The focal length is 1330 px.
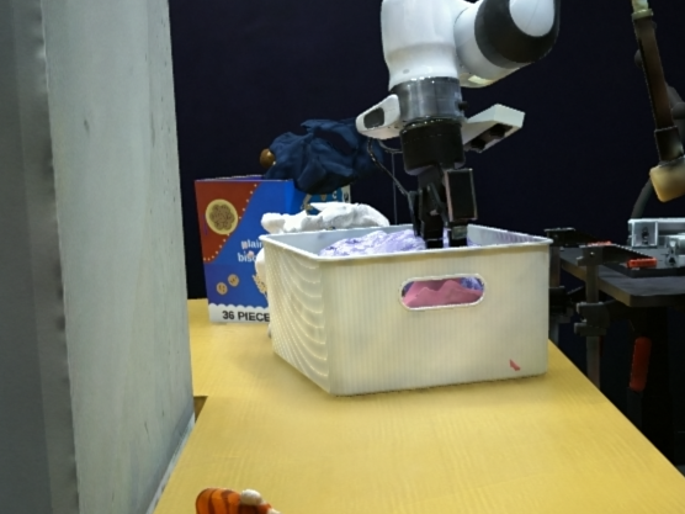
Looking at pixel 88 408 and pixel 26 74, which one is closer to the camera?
pixel 26 74

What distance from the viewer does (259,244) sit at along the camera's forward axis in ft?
6.96

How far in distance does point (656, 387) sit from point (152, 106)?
96.4cm

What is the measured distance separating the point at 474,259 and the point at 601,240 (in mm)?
607

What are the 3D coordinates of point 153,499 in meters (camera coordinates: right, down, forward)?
(-0.169, 0.218, 1.188)

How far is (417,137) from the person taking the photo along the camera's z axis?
1.60 m

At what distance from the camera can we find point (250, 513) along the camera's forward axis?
40.33 inches

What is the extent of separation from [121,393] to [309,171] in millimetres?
1075

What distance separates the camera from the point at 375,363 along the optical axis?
59.95 inches

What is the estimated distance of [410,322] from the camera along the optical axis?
1.53 metres

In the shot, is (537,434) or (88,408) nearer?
(88,408)

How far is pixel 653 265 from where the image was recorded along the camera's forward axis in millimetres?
1815

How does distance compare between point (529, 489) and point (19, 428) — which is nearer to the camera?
point (19, 428)

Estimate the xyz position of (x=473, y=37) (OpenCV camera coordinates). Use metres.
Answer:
(0.158, -0.264, 1.599)

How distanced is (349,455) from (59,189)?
51.0 centimetres

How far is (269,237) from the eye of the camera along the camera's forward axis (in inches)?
72.96

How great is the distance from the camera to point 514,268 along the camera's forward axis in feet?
5.09
